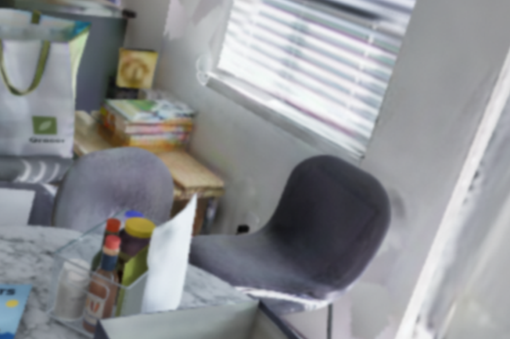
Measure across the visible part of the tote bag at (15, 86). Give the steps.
Physical size ≈ 54.1 cm
Edges: (12, 154), (19, 9)
Size in the image = sqrt((19 - 12)^2 + (154 - 9)^2) = 145 px
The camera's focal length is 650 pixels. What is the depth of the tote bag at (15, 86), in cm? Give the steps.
Depth = focal length * physical size / size in the image = 650 * 54.1 / 145 = 242.5 cm
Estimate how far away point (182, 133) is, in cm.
288.0
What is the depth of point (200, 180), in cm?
265.8
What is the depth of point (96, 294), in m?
1.083
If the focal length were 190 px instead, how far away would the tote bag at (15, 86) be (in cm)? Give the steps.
Depth = focal length * physical size / size in the image = 190 * 54.1 / 145 = 70.9 cm
